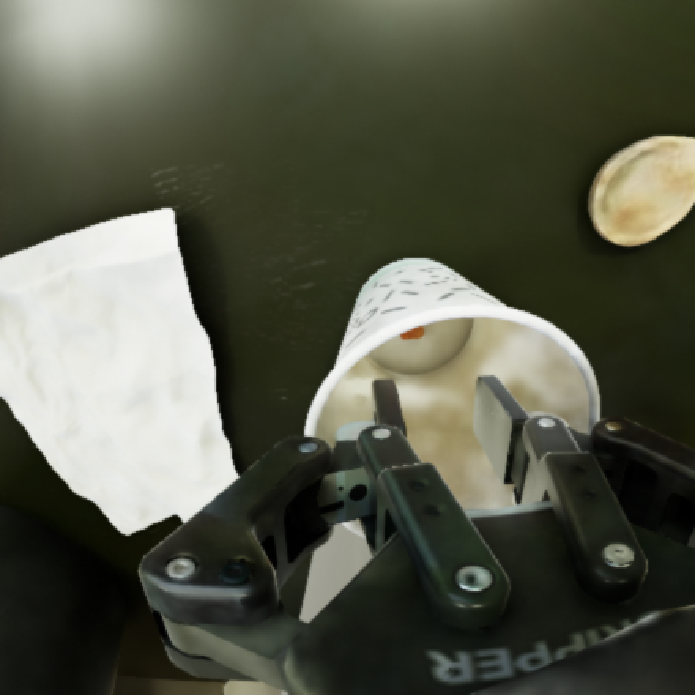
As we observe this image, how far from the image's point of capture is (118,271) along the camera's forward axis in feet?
0.709

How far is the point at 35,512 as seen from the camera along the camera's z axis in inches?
12.10

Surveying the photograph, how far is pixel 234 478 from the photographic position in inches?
10.85

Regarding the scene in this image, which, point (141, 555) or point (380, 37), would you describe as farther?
point (141, 555)

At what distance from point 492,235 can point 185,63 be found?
0.168m

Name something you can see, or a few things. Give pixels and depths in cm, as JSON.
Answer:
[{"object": "crumpled white tissue", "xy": [111, 303], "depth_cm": 23.4}, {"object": "wooden spoon", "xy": [645, 177], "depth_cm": 20.3}]

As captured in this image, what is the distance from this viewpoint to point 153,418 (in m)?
0.263

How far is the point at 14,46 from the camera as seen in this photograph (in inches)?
7.10

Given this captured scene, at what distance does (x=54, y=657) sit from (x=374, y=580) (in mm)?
290

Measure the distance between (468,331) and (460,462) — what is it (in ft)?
0.245

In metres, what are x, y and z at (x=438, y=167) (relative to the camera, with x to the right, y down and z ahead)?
(0.043, -0.082, 0.212)

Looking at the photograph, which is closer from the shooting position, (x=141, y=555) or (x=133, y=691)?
(x=141, y=555)

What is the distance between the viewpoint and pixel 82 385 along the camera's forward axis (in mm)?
252

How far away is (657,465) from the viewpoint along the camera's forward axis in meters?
0.102

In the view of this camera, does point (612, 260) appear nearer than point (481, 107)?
No

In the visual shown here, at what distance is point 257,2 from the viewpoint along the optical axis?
180mm

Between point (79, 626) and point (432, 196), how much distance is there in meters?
0.351

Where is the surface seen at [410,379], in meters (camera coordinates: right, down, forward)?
(0.032, 0.016, 0.244)
